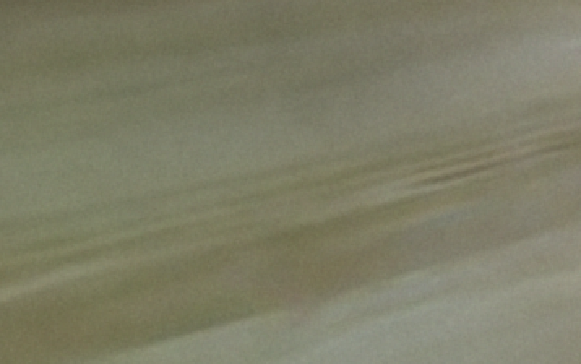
3D dist the point at (174,329) to the point at (279,174) ... 8.0 cm
farther from camera (the point at (174,329) vs the point at (81,10)) ... The point at (81,10)
measured depth of the point at (262,244) ... 37.2 cm
line length the point at (302,122) to the point at (62,69) ... 10.5 cm
point-to-point distance the point at (125,202)–the point at (81,10) ... 9.8 cm
the point at (125,202) depth estimate ... 37.4 cm
depth at the point at (279,174) ... 38.8 cm
the point at (62,69) distance from viewpoint ... 40.0 cm
